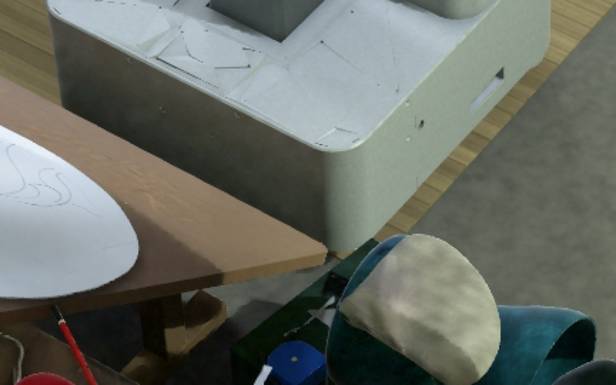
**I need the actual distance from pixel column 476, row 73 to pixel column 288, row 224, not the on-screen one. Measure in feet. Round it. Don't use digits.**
one foot

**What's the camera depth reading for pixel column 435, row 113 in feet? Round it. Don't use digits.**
twelve feet

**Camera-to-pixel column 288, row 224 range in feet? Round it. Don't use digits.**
twelve feet

